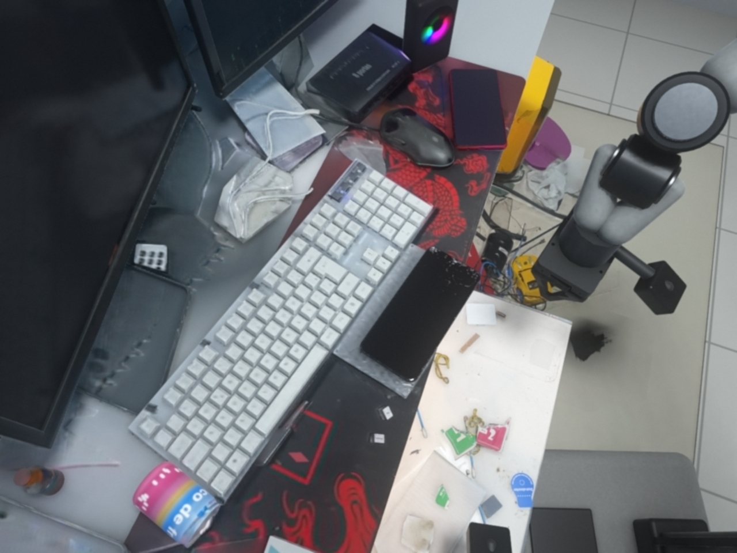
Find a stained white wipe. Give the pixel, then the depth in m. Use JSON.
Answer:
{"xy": [414, 540], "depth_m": 0.646}

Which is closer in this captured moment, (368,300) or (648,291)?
(648,291)

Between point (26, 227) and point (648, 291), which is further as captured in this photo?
point (648, 291)

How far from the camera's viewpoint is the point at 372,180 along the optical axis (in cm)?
69.5

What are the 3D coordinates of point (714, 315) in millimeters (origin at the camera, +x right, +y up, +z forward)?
(1106, -126, 1659)

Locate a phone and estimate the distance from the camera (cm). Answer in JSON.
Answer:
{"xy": [470, 114], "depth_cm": 76.2}

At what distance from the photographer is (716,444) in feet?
4.852

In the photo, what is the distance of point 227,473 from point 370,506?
151 mm

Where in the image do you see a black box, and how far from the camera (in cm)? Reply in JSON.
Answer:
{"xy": [353, 91], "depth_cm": 75.3}

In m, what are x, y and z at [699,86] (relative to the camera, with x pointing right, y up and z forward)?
(0.264, 0.152, 0.415)

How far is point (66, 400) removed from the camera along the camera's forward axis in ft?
1.649

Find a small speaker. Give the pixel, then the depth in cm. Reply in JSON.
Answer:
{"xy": [425, 36], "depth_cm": 74.9}

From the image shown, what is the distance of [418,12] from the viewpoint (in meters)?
0.707

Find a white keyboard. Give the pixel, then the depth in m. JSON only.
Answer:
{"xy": [292, 323], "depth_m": 0.604}

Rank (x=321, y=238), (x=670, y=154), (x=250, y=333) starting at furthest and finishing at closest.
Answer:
1. (x=321, y=238)
2. (x=250, y=333)
3. (x=670, y=154)

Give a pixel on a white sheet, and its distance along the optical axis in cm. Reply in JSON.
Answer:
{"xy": [454, 480], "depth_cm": 68.0}

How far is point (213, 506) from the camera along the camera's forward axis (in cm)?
50.3

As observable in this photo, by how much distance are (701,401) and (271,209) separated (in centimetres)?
147.1

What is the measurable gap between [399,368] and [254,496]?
0.661ft

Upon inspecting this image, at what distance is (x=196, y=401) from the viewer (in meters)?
0.564

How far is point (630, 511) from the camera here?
1.216 m

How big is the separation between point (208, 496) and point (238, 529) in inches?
1.90

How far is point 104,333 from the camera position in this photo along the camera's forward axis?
2.016 feet
